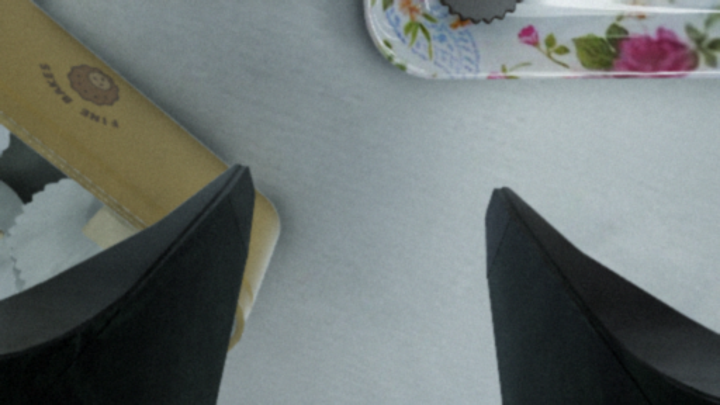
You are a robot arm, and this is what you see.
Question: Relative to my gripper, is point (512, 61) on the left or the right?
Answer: right

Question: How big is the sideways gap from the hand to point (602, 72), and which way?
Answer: 0.072 m to the right or so.

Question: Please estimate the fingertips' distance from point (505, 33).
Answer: 0.112 m from the fingertips.

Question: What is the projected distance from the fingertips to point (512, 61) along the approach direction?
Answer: 0.080 m forward.

